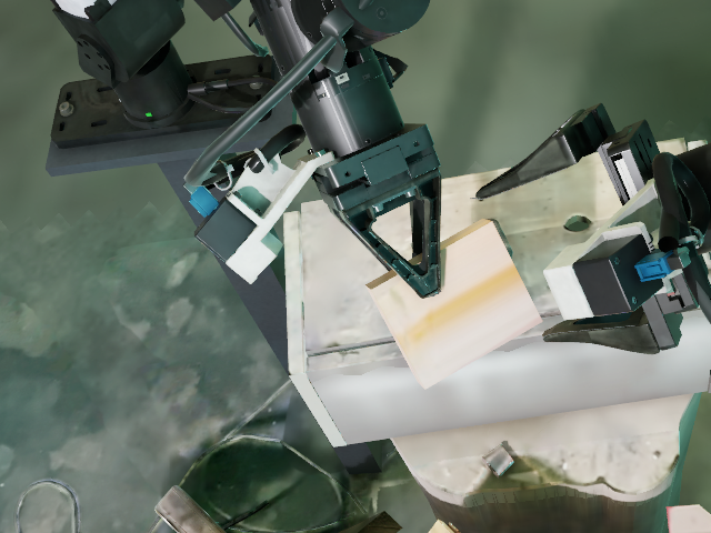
**How far does the small wood offcut located at (499,460) lie from the point of view of this shot?**
Somewhere near 32.9 inches.

**From the camera, how far is the spot at pixel (364,180)?**
That's 23.8 inches.

**Which of these is closer to the viewer: the pale wooden block located at (446,324) or the spot at pixel (164,50)?**
The pale wooden block located at (446,324), I think.

**Checking: how far is the spot at pixel (699,144) from my camera right now?**
About 31.1 inches from the camera.

**What distance separates the spot at pixel (280,63) from the camera?**
Close to 24.2 inches.

